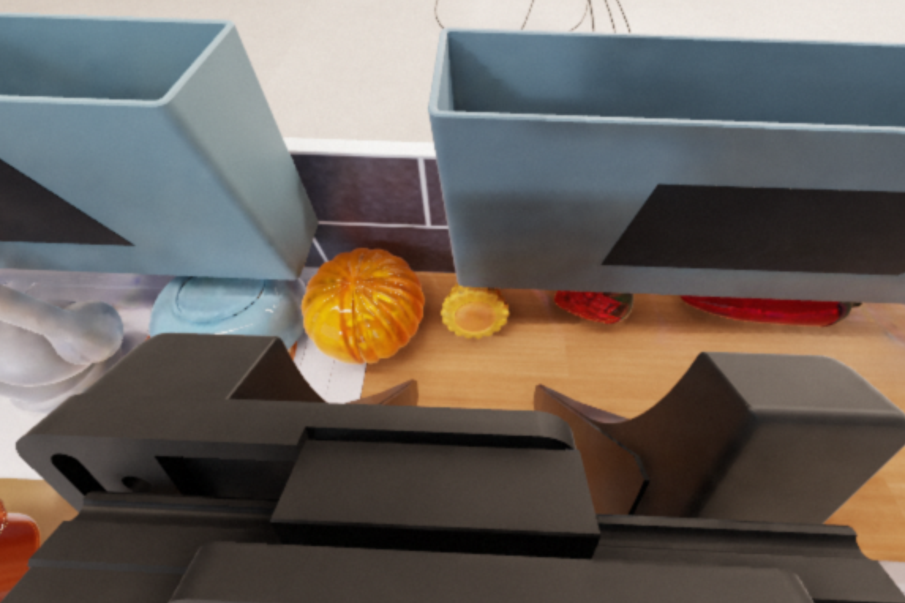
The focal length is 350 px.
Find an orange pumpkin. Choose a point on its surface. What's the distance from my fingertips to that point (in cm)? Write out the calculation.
Where the fingertips would meet: at (476, 390), depth ~ 15.5 cm
Orange pumpkin: at (379, 297), depth ~ 17.6 cm
Forward = object depth - fingertip depth = 17.6 - 15.5 = 2.1 cm
Right of the fingertips ~ -4.7 cm
Down from the fingertips ~ -3.8 cm
Straight-line distance = sqrt(forward**2 + right**2 + down**2) = sqrt(2.1**2 + (-4.7)**2 + (-3.8)**2) = 6.4 cm
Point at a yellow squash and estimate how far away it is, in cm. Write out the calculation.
Position in the image: (490, 308)
Opposite edges: (442, 308), (508, 316)
Span in the image = sqrt((508 - 442)**2 + (316 - 308)**2) = 66 px
True span ~ 3.8 cm
Depth = focal length * true span / span in the image = 350 * 3.8 / 66 = 20.2 cm
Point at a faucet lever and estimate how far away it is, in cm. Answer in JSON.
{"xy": [90, 322], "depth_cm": 16.0}
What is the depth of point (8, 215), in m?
0.130
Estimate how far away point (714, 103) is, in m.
0.126
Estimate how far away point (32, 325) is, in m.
0.140
